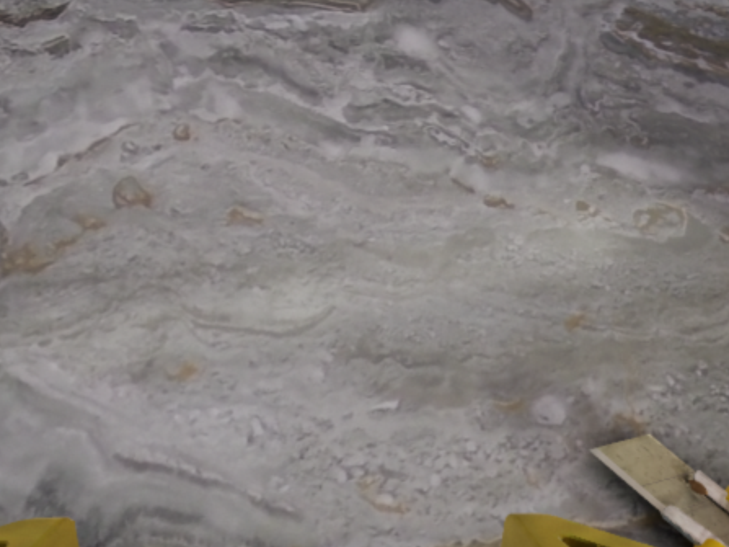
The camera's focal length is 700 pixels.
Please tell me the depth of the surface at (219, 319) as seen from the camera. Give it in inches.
Maybe 9.3 in.
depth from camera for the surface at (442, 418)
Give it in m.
Close to 0.225 m.
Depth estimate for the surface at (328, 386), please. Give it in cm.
Roughly 22.7 cm.
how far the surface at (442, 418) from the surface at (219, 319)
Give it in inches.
I'd say 3.2 in.
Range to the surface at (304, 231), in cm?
It's about 25.5 cm away.
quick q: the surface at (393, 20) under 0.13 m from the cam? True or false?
False
